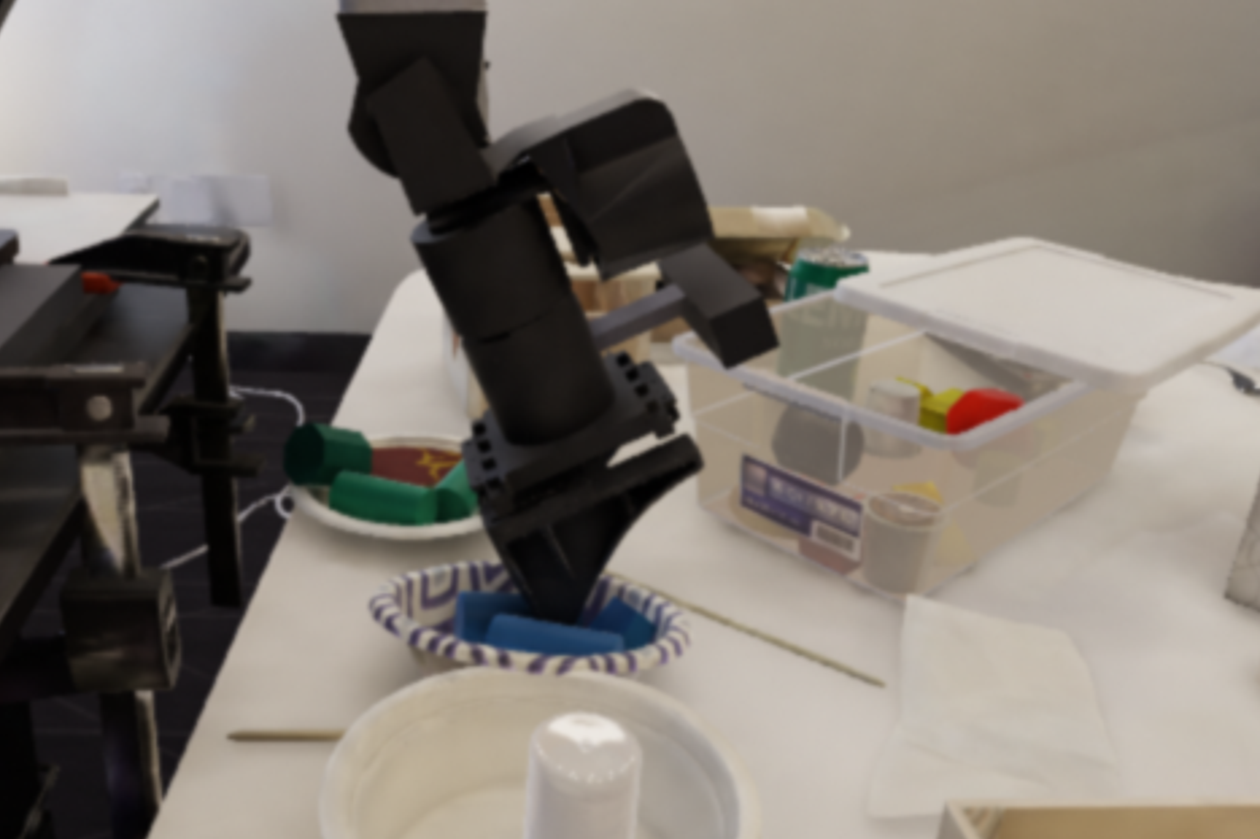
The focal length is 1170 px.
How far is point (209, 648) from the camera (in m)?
1.873
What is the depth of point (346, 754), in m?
0.423
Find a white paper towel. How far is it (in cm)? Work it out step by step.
Position in the image: (978, 735)
Edge pixels: (901, 707), (1111, 747)
Apparent size = sqrt((1111 - 901)**2 + (747 - 707)**2) = 214 px
Actual size ~ 9.6 cm
Distance from the camera = focal length * actual size / apparent size = 1170 * 9.6 / 214 = 52.5 cm
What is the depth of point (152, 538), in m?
2.195
